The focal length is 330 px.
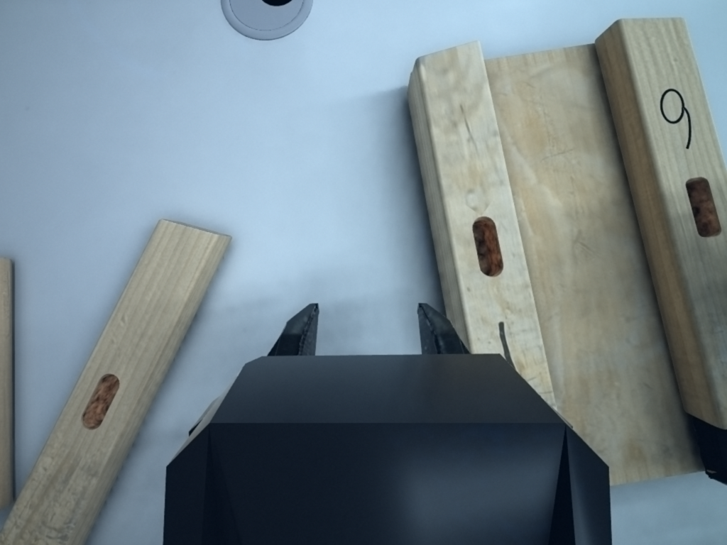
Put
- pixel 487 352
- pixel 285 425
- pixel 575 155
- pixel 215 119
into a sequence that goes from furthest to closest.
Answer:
pixel 215 119 > pixel 575 155 > pixel 487 352 > pixel 285 425

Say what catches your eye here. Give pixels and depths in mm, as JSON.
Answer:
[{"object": "slotted wooden plank", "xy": [160, 322], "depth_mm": 177}]

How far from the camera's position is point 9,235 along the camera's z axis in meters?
0.203

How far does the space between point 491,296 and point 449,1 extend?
0.198 meters

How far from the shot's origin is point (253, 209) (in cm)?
20.3

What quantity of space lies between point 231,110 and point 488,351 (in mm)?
207

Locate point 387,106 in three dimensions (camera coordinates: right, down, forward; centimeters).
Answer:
(1.5, -10.5, 20.9)

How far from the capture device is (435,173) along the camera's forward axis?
0.166 m

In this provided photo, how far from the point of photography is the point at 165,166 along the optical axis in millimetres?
206

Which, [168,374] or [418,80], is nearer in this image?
[418,80]

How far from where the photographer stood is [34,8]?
21.9 cm

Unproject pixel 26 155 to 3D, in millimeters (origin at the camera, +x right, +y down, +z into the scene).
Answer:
(-212, -74, 208)

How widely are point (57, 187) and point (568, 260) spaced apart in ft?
0.999

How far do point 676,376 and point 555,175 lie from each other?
119mm

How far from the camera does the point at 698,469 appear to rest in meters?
0.165

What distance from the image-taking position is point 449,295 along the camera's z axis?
7.02 inches

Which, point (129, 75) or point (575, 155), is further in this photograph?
point (129, 75)

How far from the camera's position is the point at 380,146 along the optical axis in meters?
0.206
